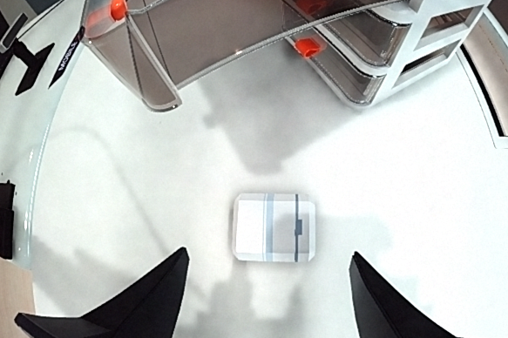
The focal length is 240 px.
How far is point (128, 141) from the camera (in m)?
0.193
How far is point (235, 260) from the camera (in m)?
0.160
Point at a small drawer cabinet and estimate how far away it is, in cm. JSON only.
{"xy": [159, 16], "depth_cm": 5.0}
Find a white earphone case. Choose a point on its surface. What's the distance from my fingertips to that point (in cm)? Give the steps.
Where the fingertips would meet: at (268, 264), depth ≈ 10.4 cm
White earphone case: at (257, 226), depth ≈ 14.7 cm
Forward = object depth − fingertip depth = 14.7 − 10.4 = 4.3 cm
Right of the fingertips ≈ -1.0 cm
Down from the fingertips ≈ -0.7 cm
Distance = √(forward² + right² + down²) = √(4.3² + (-1.0)² + (-0.7)²) = 4.5 cm
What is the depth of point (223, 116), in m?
0.199
